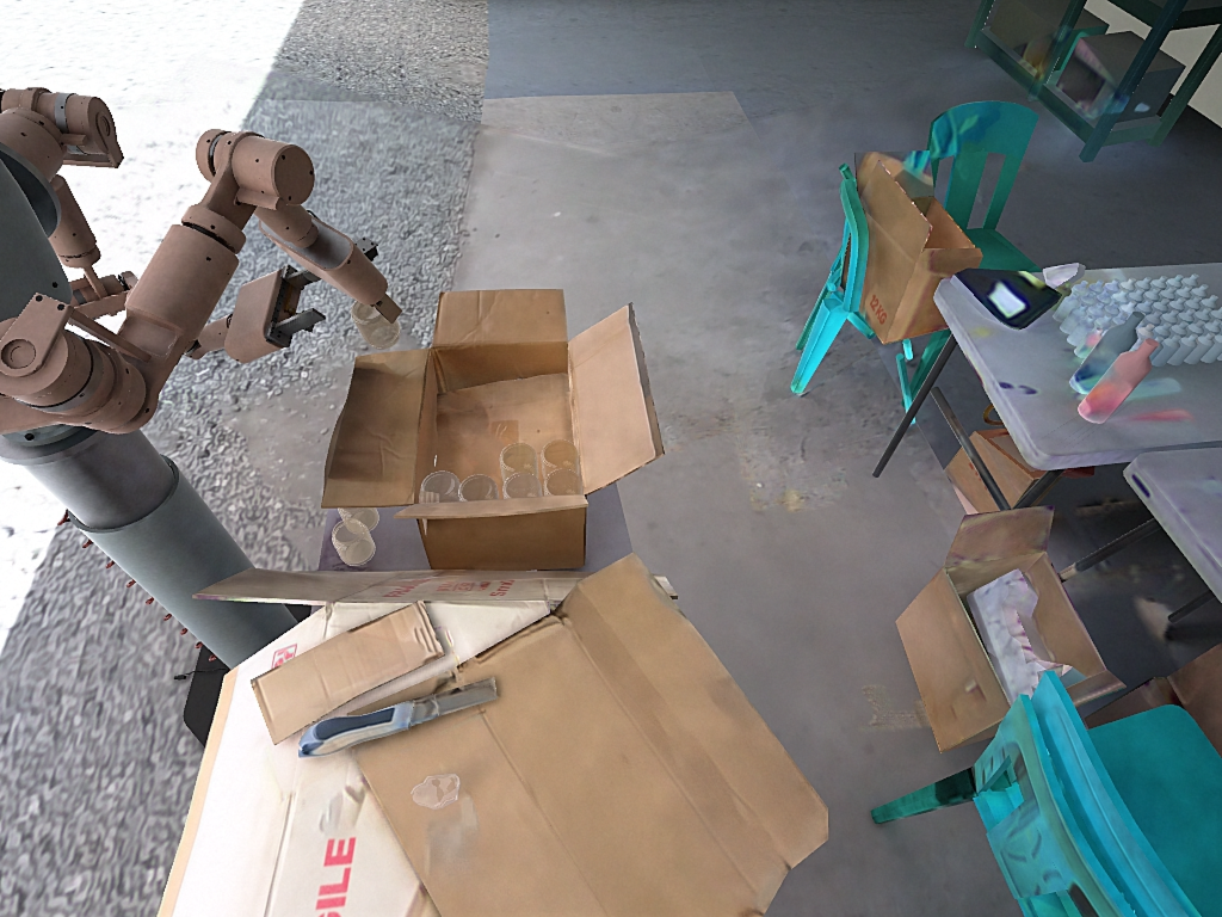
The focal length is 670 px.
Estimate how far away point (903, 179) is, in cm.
202.3
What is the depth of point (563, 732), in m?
0.76
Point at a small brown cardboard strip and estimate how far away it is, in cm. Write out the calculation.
Location: (383, 644)
Edge pixels: (331, 638), (360, 695)
Size in the image = sqrt((360 - 331)^2 + (695 - 638)^2) = 64 px
Physical size: about 7.8 cm
Distance = focal length * physical size / size in the image = 670 * 7.8 / 64 = 81.7 cm
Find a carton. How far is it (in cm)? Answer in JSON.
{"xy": [942, 615], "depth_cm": 165.2}
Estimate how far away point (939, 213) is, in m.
2.03
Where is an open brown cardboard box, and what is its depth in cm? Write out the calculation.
Location: (400, 397)
Edge pixels: (334, 429), (659, 429)
Size in the image = 659 - 334 = 325 px
Physical size: about 53.4 cm
Distance = focal length * physical size / size in the image = 670 * 53.4 / 325 = 110.1 cm
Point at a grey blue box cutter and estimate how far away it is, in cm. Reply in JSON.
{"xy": [338, 728], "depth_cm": 72.9}
